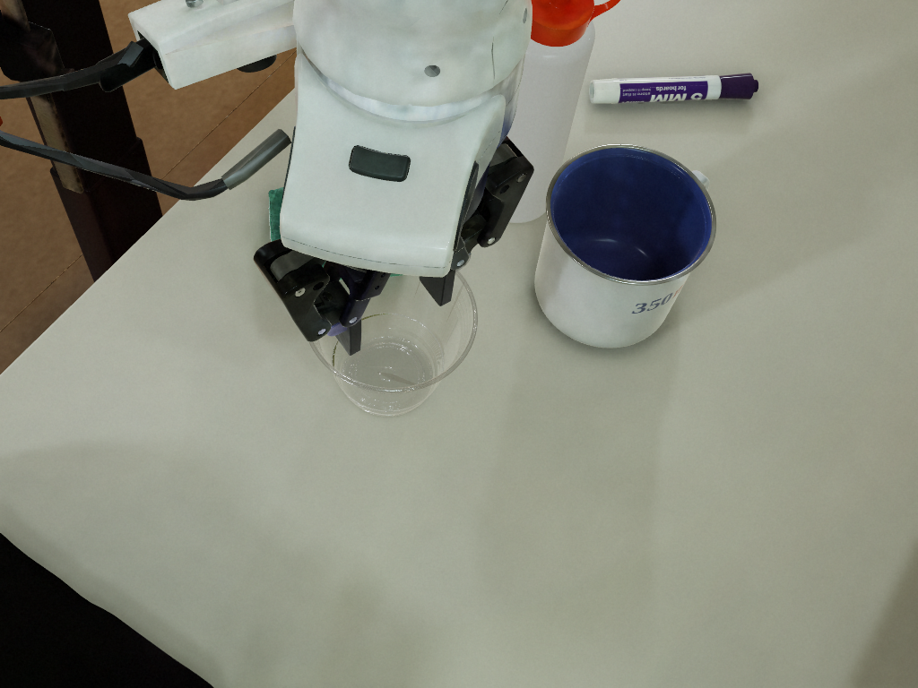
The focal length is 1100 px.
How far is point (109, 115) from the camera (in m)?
1.007
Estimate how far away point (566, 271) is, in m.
0.634
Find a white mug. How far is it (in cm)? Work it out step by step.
Pixel: (616, 240)
Endpoints: (612, 347), (640, 146)
Size in pixels = √((640 - 612)² + (347 - 146)²) = 203 px
Physical size ≈ 12.2 cm
Depth = focal length · physical size / size in pixels = 1100 · 12.2 / 203 = 66.1 cm
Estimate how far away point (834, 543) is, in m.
0.638
